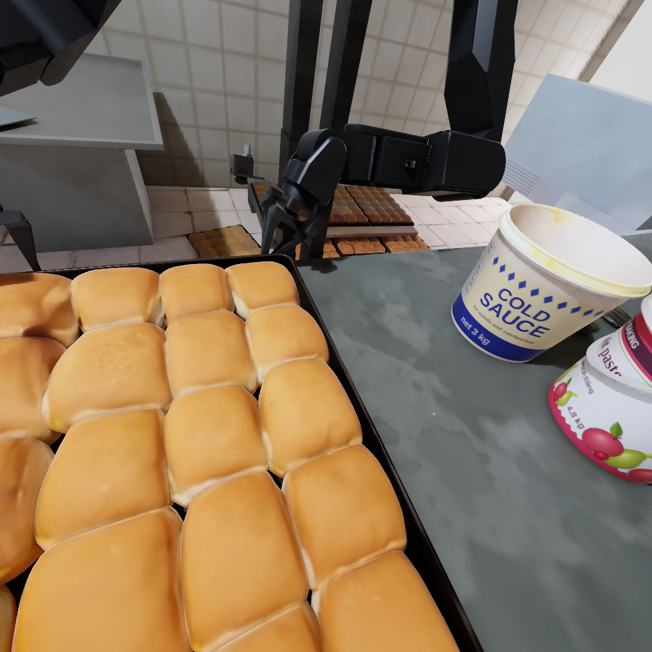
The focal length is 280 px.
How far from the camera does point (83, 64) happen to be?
1319 millimetres

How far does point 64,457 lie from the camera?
20.4 centimetres

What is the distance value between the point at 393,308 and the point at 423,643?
369 mm

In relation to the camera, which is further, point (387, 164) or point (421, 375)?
point (387, 164)

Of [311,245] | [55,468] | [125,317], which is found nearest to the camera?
[55,468]

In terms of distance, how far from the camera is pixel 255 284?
366mm

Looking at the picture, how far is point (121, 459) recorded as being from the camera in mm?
208

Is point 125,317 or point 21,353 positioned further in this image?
point 125,317

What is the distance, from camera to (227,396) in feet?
0.848

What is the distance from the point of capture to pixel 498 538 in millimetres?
270

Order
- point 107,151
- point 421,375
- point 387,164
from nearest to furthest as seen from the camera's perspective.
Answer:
point 421,375, point 387,164, point 107,151

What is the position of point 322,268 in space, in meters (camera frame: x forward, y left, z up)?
(0.496, 0.007, 0.099)

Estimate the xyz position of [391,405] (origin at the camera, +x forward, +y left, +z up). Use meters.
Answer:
(0.343, -0.078, -0.097)

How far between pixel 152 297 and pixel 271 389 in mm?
182

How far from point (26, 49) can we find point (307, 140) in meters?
0.371

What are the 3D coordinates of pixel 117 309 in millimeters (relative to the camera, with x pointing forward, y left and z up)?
(298, 222, 18)

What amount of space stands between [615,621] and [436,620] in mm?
198

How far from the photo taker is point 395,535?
21.3cm

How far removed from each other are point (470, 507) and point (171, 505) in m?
0.279

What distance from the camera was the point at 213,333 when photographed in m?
0.304

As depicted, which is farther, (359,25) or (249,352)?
(359,25)

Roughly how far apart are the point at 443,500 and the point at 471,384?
162mm

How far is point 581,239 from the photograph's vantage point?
0.418m
